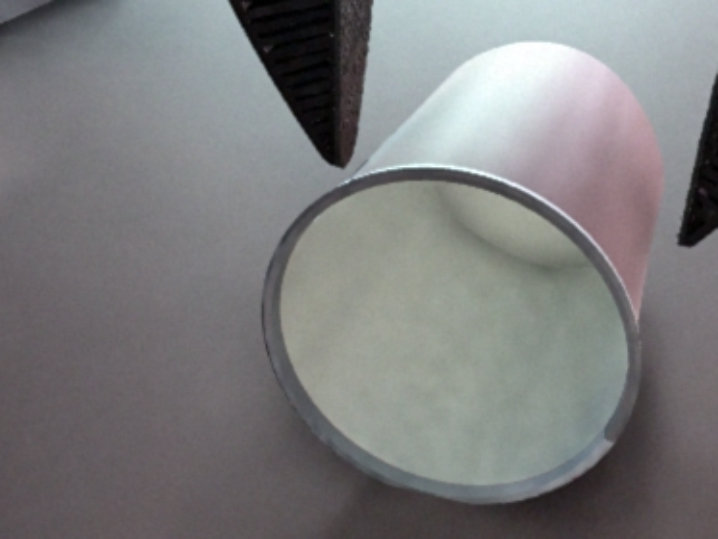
Query: depth of the spot at pixel [528, 455]
Answer in a sentence.
Result: It's roughly 42.8 cm from the lens.
Query: Quick check: how far is the spot at pixel [666, 224] from the spot at pixel [611, 139]? Tell me briefly.
Result: roughly 7.6 cm
Query: Is the spot at pixel [24, 276] nearer than 110 cm to the camera or not? True or false?
Result: true
Query: The spot at pixel [707, 20] closer than 110 cm to the lens? True or false?
Result: true
Query: In terms of distance from the camera, does the spot at pixel [611, 139] exceed the spot at pixel [666, 224]? True or false?
Result: false
